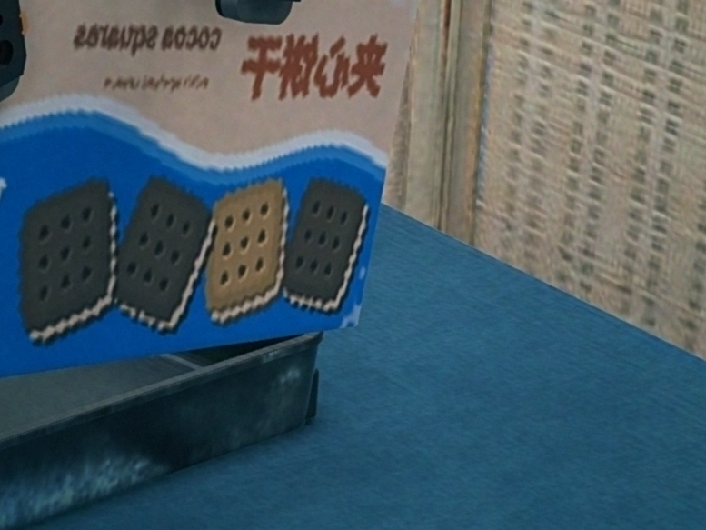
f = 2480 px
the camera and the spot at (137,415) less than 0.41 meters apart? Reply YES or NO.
NO
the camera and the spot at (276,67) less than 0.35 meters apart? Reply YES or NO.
NO
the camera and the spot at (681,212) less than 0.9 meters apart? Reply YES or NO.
NO
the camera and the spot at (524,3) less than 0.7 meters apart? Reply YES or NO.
NO
